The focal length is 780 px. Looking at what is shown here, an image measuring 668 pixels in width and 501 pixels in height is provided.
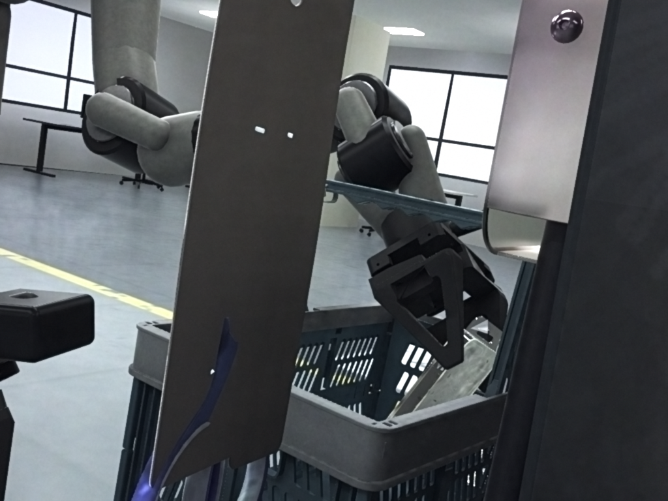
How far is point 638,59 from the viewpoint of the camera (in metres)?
0.10

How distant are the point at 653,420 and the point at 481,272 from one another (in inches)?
19.15

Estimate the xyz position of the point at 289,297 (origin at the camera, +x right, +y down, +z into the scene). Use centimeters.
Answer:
(-1.5, 1.7, 27.4)

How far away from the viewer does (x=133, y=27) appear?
848 mm

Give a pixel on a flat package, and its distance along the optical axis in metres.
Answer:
(229, 398), 0.254 metres

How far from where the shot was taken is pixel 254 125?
0.24 metres

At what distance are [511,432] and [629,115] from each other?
0.09m

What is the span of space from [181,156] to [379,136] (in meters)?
0.23

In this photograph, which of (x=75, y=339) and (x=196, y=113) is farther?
(x=196, y=113)

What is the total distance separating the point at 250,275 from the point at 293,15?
83 mm

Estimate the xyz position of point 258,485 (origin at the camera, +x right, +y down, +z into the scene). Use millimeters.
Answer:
(-28, 87, 289)

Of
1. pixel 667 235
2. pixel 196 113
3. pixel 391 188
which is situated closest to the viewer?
pixel 667 235

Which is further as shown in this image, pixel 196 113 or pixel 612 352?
pixel 196 113

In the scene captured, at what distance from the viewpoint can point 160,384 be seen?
0.48 meters

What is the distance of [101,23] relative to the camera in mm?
849

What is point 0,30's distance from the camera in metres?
0.87

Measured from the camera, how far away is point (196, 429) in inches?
9.47

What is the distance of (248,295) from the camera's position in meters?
0.25
